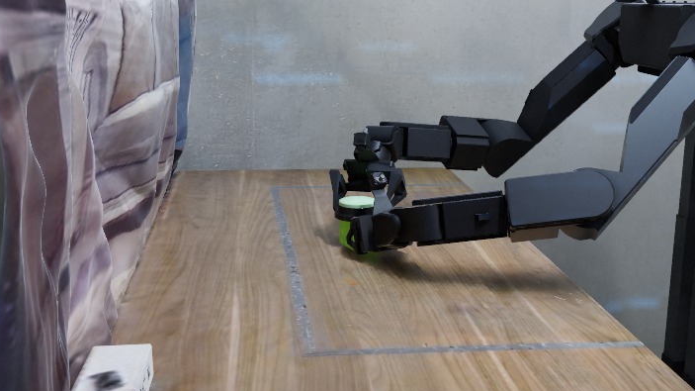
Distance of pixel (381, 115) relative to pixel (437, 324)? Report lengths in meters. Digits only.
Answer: 1.19
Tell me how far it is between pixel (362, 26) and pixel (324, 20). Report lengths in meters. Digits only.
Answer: 0.10
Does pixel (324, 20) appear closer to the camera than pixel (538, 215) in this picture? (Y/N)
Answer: N.
